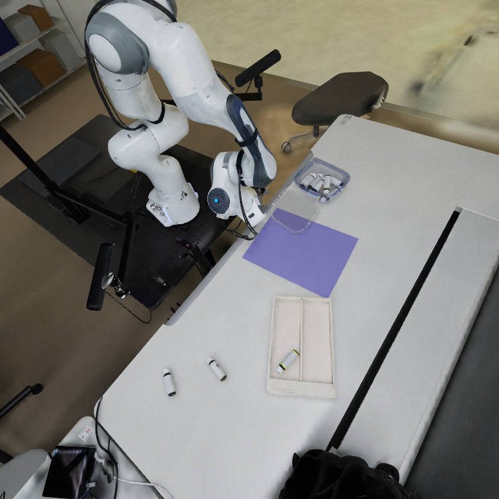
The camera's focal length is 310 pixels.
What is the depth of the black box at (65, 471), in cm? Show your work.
True size ~ 12.2 cm
Edges: (49, 467), (91, 477)
Apparent size = sqrt((91 - 49)**2 + (477 - 467)**2) = 43 px
Depth = focal length * true size / apparent size = 310 * 12.2 / 43 = 88.0 cm
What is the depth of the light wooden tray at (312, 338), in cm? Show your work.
True size ~ 29.3 cm
Edges: (300, 396), (305, 297)
Apparent size = sqrt((305 - 300)**2 + (396 - 297)**2) = 99 px
Depth = focal length * true size / apparent size = 310 * 29.3 / 99 = 91.7 cm
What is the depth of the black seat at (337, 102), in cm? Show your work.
True size ~ 65.6 cm
Edges: (293, 120), (387, 83)
Apparent size = sqrt((387 - 293)**2 + (120 - 83)**2) = 101 px
Depth = focal length * true size / apparent size = 310 * 65.6 / 101 = 201.3 cm
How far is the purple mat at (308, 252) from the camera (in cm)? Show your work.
True size ~ 32.9 cm
Edges: (261, 229), (343, 269)
Apparent size = sqrt((343 - 261)**2 + (269 - 229)**2) = 91 px
Depth = focal length * true size / apparent size = 310 * 32.9 / 91 = 112.1 cm
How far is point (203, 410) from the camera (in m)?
0.89
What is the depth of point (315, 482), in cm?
65.1
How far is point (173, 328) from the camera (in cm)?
103.4
